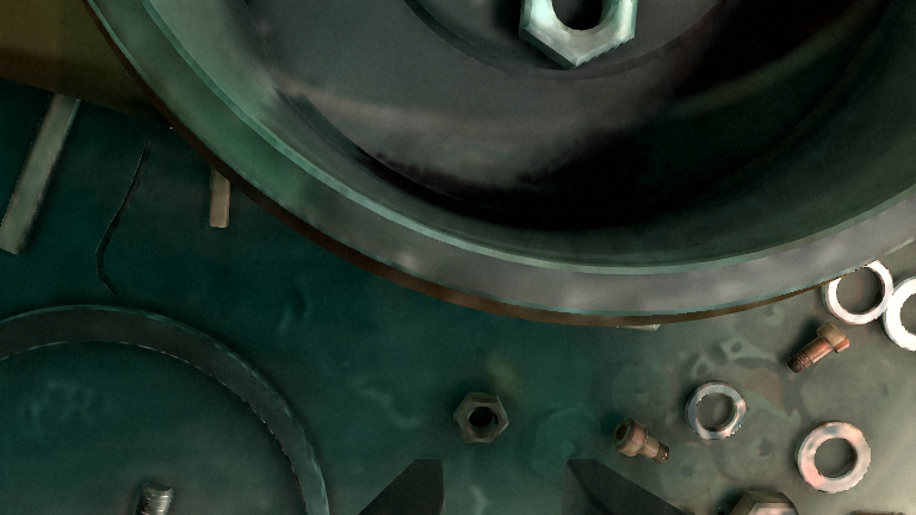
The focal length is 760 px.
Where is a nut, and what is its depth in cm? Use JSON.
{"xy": [573, 45], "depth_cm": 8.2}
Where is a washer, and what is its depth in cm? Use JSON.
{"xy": [835, 428], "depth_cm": 14.1}
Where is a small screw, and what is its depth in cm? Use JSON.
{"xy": [633, 430], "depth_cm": 13.5}
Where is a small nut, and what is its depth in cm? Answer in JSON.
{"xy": [470, 401], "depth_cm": 13.5}
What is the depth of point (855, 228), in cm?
6.1
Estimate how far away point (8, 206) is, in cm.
13.0
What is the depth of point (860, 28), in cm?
9.0
